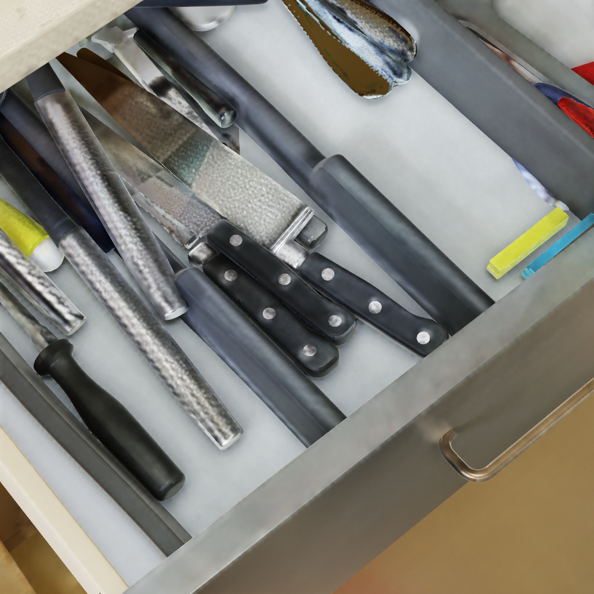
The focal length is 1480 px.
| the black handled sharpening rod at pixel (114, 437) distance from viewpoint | 809 millimeters |
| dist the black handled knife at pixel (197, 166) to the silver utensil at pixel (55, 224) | 93 millimeters |
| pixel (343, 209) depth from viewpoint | 879 millimeters |
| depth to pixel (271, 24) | 964 millimeters |
